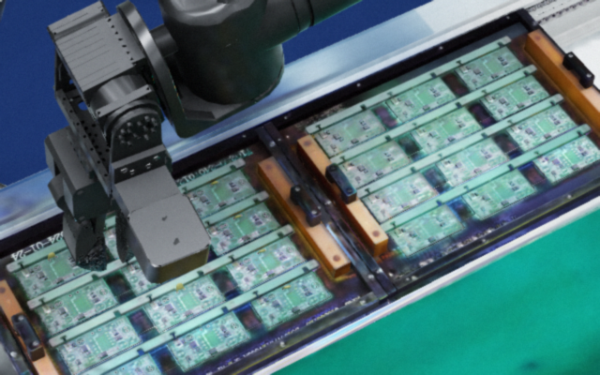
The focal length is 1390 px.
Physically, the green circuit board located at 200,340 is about 0.07 m in length.
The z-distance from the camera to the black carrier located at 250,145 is 1.37 m.
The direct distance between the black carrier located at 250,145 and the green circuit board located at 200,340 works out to 0.22 m.
